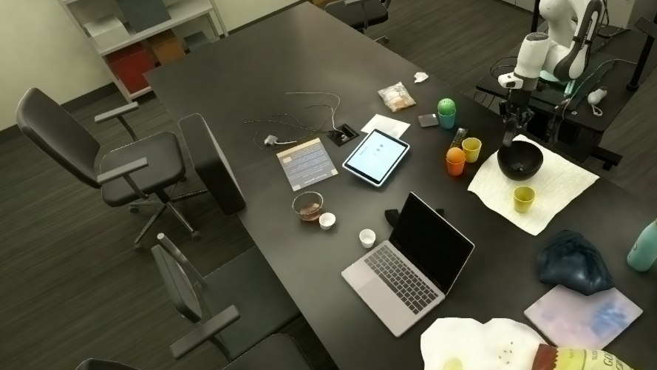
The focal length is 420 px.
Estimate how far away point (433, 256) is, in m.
1.419
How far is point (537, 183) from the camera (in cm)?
166.3
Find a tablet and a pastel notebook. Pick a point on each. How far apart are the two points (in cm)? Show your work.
Tablet: at (386, 149), depth ≈ 183.2 cm
Pastel notebook: at (587, 325), depth ≈ 127.1 cm
Gap across the image ≈ 82.8 cm
Depth gap = 183.2 - 127.1 = 56.1 cm
Distance = √(gap across the image² + depth gap²) = √(82.8² + 56.1²) = 100.0 cm
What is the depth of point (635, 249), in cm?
133.2
